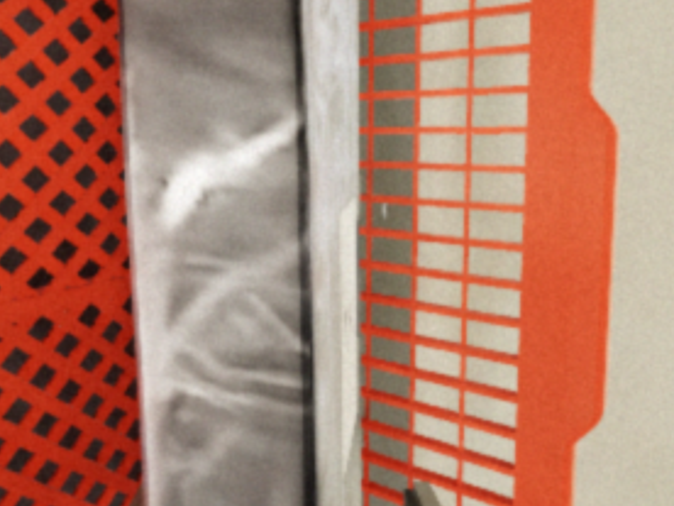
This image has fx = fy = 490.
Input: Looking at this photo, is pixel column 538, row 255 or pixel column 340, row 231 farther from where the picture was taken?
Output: pixel column 538, row 255
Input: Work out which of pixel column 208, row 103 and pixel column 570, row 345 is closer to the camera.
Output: pixel column 208, row 103
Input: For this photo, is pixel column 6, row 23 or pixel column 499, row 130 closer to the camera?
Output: pixel column 6, row 23
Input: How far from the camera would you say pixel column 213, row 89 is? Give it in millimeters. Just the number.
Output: 80
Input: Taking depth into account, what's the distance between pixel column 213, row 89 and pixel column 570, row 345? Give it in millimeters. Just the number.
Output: 131
